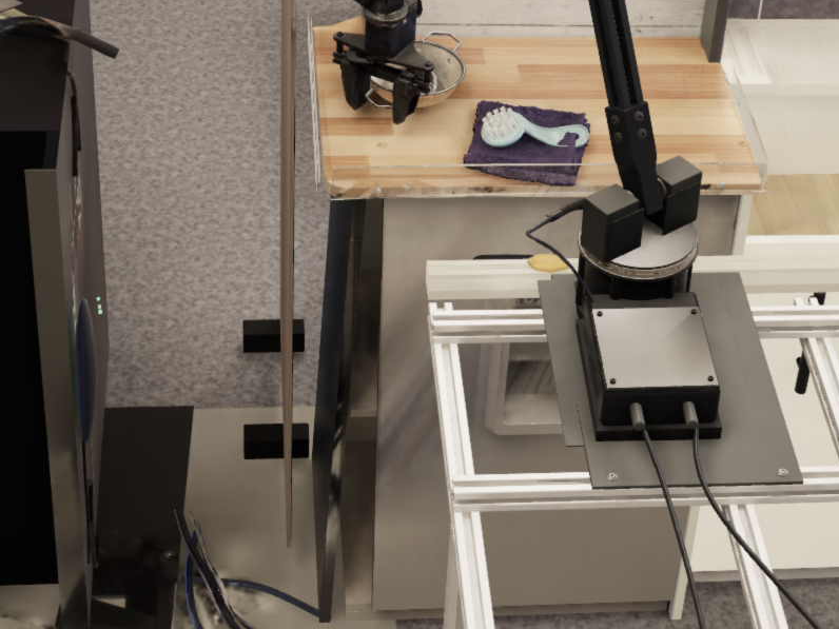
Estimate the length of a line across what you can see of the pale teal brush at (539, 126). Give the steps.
Real size ≈ 9.8 cm
Edges: (482, 126), (585, 127)
Apparent size = √((585 − 482)² + (127 − 126)²) = 103 px
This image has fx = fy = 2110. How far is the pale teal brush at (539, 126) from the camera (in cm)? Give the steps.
Distance = focal length × real size ÷ apparent size = 2110 × 9.8 ÷ 103 = 200.8 cm
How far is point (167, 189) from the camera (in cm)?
284.7
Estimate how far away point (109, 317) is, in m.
2.62
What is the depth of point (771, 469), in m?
1.60
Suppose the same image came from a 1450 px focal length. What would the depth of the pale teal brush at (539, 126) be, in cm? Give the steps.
Distance = focal length × real size ÷ apparent size = 1450 × 9.8 ÷ 103 = 138.0 cm
